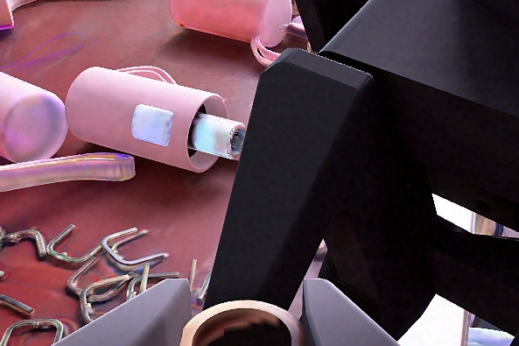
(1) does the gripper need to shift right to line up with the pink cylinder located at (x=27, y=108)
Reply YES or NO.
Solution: NO
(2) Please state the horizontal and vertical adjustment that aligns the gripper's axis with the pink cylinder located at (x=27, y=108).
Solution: 96 mm to the left; 42 mm down
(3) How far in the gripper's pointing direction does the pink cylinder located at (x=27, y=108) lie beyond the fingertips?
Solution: 199 mm
